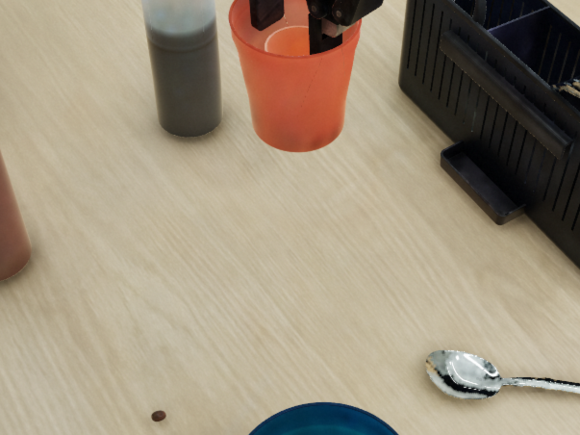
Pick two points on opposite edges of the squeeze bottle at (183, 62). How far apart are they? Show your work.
True size ≈ 4.7 cm
Endpoints: (151, 65), (220, 59)
Size in the image = sqrt((220 - 151)^2 + (65 - 59)^2) = 69 px
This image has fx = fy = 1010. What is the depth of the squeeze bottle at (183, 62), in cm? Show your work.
Distance from the camera = focal length * true size / size in the image = 1010 * 4.7 / 69 = 68.8 cm
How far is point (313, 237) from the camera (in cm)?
69.3
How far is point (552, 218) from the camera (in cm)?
69.0
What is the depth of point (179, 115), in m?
0.724
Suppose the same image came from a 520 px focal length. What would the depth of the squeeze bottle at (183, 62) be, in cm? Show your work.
Distance from the camera = focal length * true size / size in the image = 520 * 4.7 / 69 = 35.4 cm
